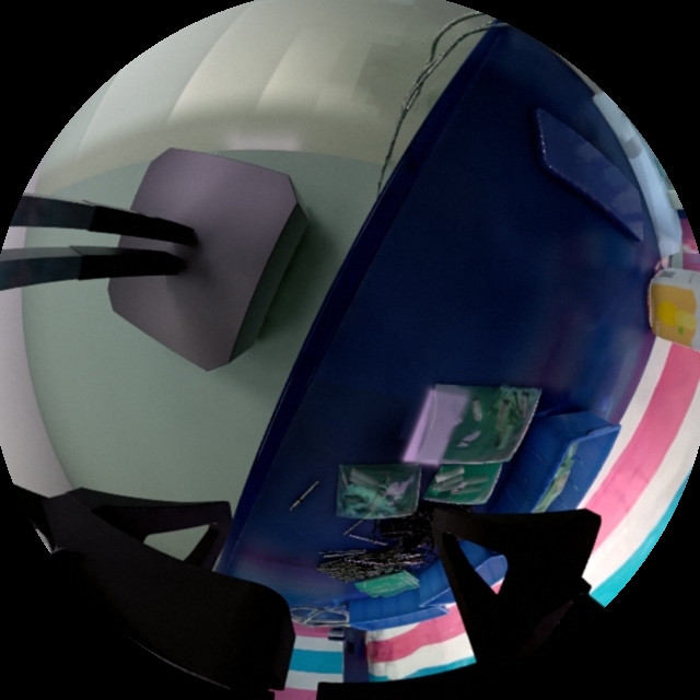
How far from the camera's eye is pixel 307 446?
165 mm

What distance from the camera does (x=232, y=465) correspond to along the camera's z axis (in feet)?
3.494

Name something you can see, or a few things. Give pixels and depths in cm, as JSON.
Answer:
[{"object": "green bag", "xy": [354, 481], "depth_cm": 16.4}]

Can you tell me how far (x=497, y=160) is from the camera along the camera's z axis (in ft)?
0.371

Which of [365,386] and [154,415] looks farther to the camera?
[154,415]

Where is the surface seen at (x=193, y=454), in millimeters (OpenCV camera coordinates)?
(-826, 550, 1055)

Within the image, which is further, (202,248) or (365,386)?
(202,248)

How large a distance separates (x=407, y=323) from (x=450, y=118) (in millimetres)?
147

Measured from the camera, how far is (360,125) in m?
0.682

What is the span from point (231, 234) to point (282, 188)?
0.183 m

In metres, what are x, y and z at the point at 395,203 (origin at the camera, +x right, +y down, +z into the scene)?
(0.026, -0.083, 0.124)

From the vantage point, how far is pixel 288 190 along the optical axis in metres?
0.542

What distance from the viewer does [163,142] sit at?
2.107ft

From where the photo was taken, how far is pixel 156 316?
621 mm

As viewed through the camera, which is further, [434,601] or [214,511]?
[434,601]

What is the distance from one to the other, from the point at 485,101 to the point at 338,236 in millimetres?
752

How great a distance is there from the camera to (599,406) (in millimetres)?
165

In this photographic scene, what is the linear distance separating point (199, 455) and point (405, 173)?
140.2 cm
